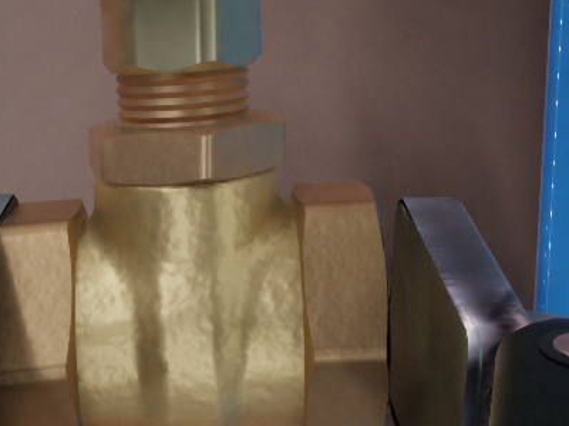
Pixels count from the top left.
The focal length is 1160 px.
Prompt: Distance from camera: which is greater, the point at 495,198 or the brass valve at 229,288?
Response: the point at 495,198

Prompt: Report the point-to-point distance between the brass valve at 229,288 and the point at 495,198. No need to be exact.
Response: approximately 11 centimeters

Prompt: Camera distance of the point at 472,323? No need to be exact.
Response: approximately 9 centimeters

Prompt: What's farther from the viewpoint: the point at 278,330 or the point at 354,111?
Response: the point at 354,111

